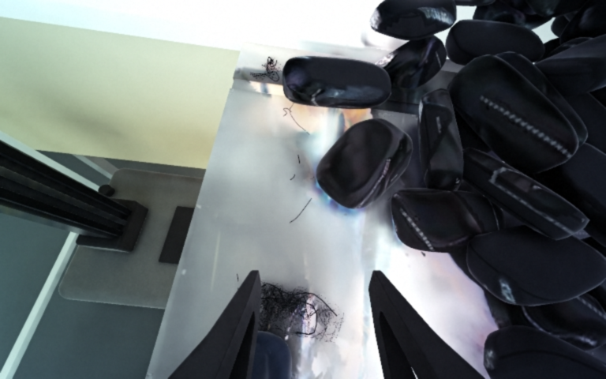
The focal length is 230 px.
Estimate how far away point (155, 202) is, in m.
0.847
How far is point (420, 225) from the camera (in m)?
0.244
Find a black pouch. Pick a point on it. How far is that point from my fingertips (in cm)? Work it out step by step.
Where the fingertips would meet: pixel (315, 278), depth ≈ 10.1 cm
Black pouch: pixel (533, 144), depth ≈ 22.9 cm
Ahead = object depth − fingertip depth = 22.9 − 10.1 = 12.8 cm
Right of the fingertips ≈ 22.3 cm
Down from the fingertips ≈ -8.3 cm
Straight-line distance = √(ahead² + right² + down²) = √(12.8² + 22.3² + (-8.3)²) = 27.0 cm
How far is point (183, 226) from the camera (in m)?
0.818
